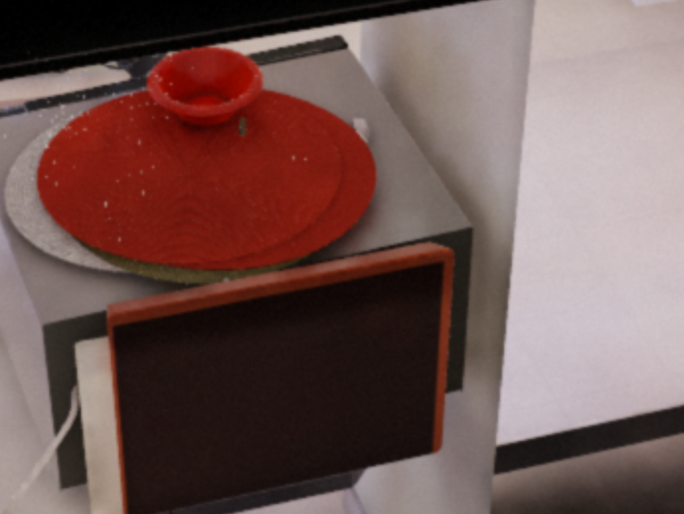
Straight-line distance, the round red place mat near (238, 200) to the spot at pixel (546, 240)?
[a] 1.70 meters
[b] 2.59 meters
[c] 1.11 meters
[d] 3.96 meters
a

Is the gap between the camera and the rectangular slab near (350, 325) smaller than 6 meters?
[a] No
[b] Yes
b

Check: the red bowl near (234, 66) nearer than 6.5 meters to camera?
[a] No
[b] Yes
b

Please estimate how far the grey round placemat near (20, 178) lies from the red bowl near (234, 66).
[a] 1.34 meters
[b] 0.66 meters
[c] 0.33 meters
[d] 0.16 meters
c

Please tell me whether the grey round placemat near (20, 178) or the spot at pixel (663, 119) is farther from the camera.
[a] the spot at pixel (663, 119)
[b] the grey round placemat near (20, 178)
a

